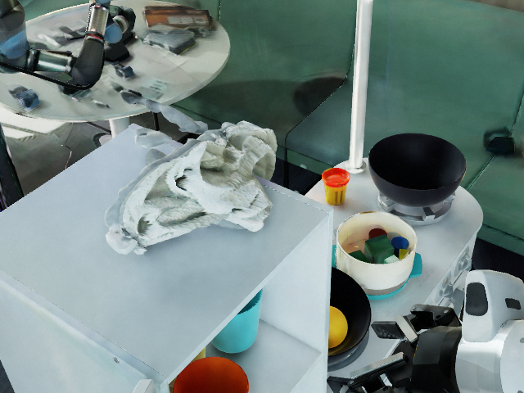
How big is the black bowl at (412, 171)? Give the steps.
Physical span ≈ 17.1 cm
Opposite edges: (369, 170), (465, 170)
Span in pixels = 465 − 369 = 96 px
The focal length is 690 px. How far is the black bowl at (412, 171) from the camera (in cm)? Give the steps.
Distance = focal length × physical span / span in pixels = 690 × 17.1 / 96 = 122.9 cm
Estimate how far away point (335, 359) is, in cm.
97.6
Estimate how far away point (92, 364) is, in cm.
60.6
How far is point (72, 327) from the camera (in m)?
0.59
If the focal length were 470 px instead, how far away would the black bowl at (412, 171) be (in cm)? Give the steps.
Distance = focal length × physical span / span in pixels = 470 × 17.1 / 96 = 83.7 cm
